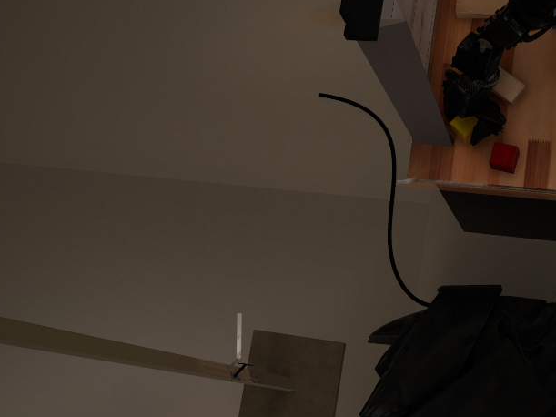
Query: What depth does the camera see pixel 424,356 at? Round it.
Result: 113 centimetres.
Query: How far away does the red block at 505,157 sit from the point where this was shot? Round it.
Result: 114 centimetres.
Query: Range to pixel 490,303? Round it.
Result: 112 centimetres.
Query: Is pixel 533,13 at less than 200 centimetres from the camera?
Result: Yes.
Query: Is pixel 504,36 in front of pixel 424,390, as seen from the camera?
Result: Yes.
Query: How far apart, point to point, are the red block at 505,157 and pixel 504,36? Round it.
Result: 21 centimetres.
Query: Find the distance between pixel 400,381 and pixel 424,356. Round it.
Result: 4 centimetres.
